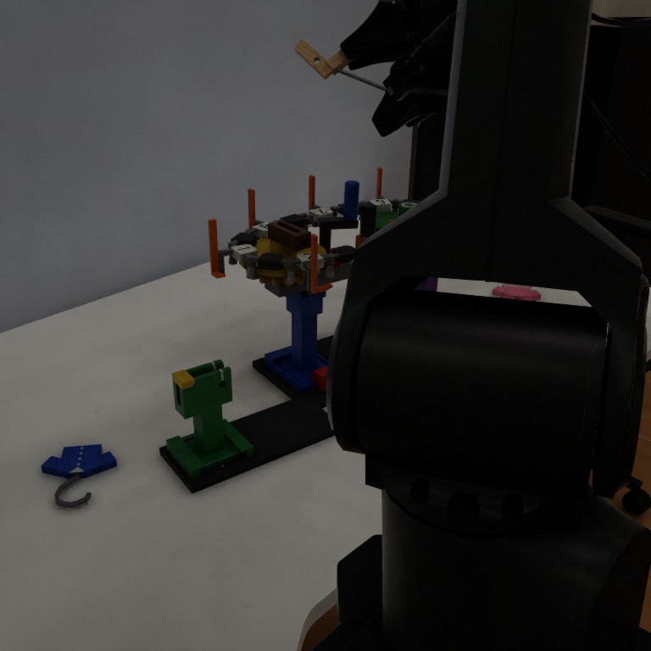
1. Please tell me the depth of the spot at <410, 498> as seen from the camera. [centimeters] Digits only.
24.3
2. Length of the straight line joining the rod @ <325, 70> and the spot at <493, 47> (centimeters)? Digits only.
65.5
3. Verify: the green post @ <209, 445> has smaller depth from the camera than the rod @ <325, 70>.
yep
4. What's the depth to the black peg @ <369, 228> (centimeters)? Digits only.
77.6
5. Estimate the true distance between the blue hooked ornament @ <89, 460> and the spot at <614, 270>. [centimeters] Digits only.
55.6
